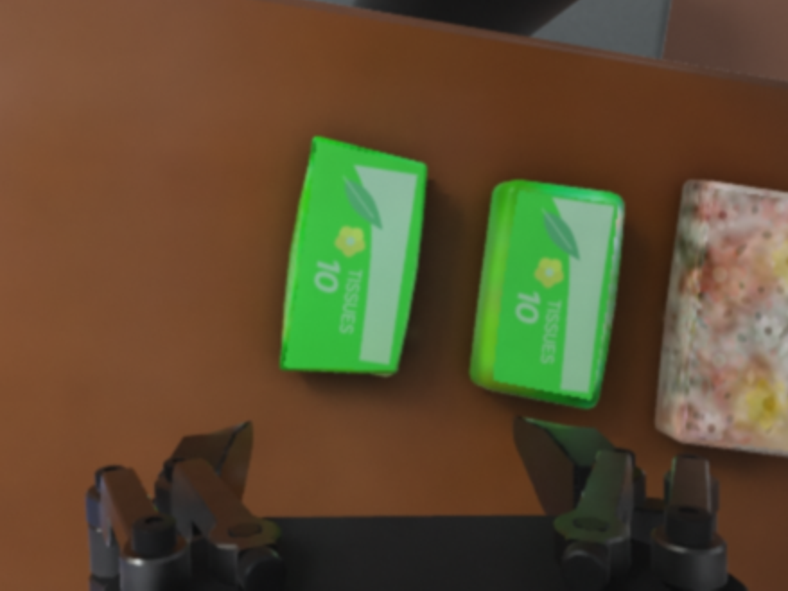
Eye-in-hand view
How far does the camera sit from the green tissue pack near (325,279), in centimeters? 29.0 cm.
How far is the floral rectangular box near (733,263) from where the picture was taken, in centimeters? 30.5 cm.
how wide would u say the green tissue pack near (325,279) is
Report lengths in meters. 0.049 m.
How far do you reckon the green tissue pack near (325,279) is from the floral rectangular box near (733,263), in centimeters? 15.9 cm.
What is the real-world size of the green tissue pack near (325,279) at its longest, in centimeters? 8.3 cm.
